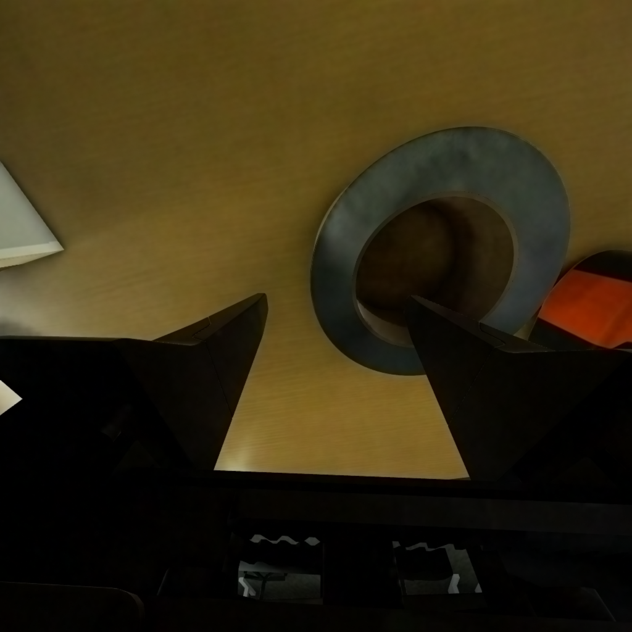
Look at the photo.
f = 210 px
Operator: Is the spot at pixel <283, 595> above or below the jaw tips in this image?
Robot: below
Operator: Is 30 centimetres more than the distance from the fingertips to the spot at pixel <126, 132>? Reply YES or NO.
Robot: YES
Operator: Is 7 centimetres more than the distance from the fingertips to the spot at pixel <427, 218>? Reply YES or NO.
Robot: NO
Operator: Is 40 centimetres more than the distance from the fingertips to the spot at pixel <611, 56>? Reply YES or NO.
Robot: YES
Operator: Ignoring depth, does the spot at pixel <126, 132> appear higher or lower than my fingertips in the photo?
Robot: higher
